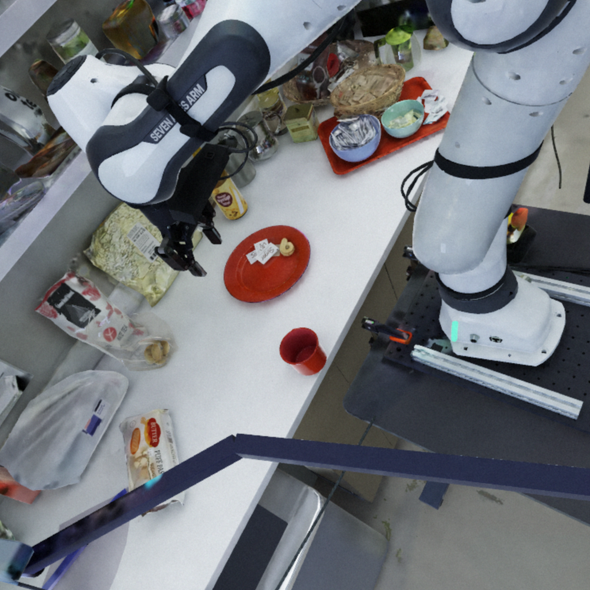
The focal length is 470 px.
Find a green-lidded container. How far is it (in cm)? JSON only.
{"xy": [400, 55], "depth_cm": 144.1}
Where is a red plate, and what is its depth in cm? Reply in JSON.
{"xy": [274, 282], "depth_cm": 127.2}
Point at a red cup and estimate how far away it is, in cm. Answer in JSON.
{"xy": [314, 358], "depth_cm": 103.8}
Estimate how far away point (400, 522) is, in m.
1.714
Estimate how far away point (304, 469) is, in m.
1.796
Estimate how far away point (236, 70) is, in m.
0.425
